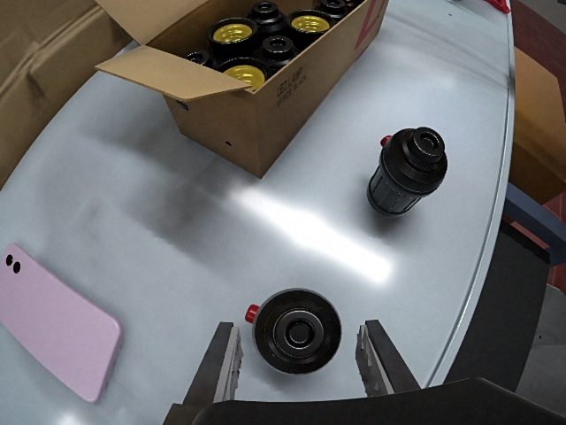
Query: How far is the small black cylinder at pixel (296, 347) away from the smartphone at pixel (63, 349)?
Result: I'd say 16.7 cm.
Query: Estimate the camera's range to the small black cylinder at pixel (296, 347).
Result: About 10.0 cm.
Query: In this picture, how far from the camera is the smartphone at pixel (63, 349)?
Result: Its depth is about 14.5 cm.
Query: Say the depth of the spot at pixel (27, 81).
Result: The camera is 18.4 cm from the spot at pixel (27, 81).
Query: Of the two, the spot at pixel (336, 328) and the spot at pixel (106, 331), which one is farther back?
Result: The spot at pixel (106, 331) is the more distant one.
